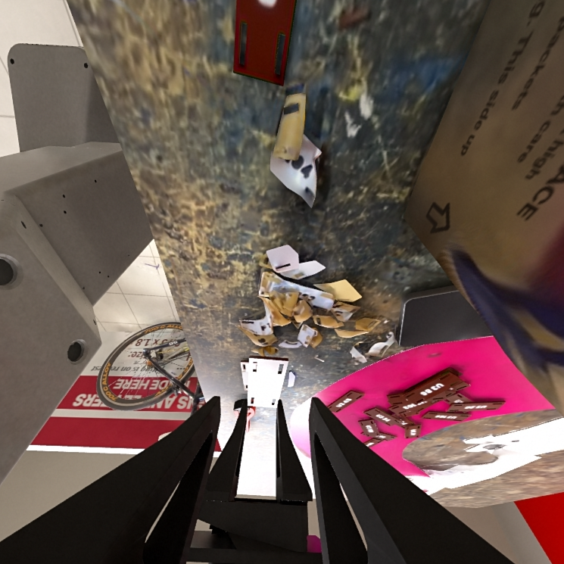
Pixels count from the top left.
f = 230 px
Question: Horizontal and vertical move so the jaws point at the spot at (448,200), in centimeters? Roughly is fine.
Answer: Right 10 cm / up 9 cm

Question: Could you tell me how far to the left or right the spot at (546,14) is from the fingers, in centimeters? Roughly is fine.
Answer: Right 10 cm

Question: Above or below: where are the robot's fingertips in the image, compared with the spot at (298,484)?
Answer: Above

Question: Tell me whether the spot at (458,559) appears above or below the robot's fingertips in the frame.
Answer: Below

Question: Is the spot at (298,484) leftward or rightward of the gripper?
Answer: Right

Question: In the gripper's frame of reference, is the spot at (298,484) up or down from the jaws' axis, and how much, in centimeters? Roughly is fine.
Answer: Down 8 cm

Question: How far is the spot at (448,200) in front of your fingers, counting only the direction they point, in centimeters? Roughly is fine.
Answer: 6 cm

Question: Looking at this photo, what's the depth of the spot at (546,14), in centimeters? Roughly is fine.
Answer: 9 cm

